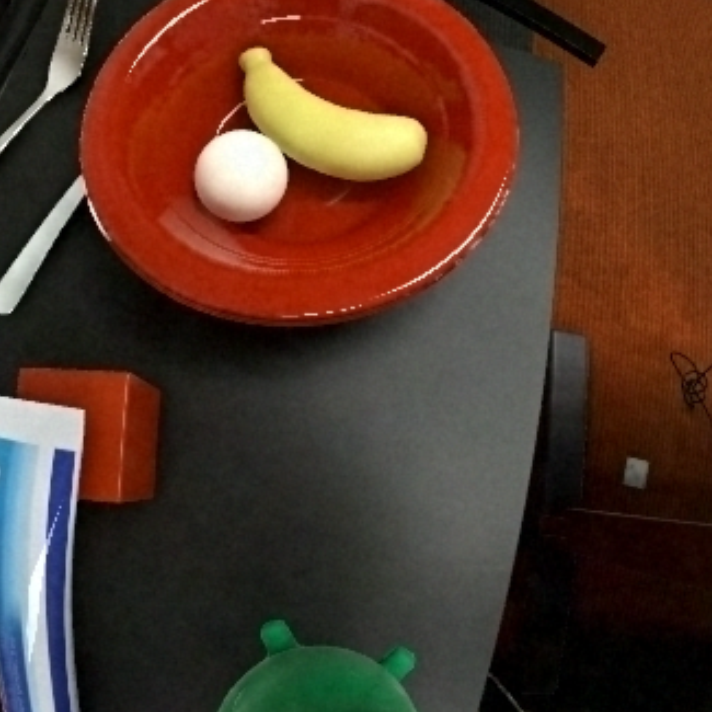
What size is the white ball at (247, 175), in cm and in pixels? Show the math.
Physical span: about 3.7 cm
Endpoints: (194, 175), (286, 175)
Span in the image = 286 - 194 = 92 px
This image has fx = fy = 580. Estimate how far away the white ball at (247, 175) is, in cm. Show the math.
Depth = focal length * physical span / span in the image = 580 * 3.7 / 92 = 23.3 cm
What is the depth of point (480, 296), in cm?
26.0
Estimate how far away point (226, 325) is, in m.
0.26
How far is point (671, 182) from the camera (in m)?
1.07
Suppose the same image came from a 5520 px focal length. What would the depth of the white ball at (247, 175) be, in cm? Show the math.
Depth = focal length * physical span / span in the image = 5520 * 3.7 / 92 = 222.0 cm
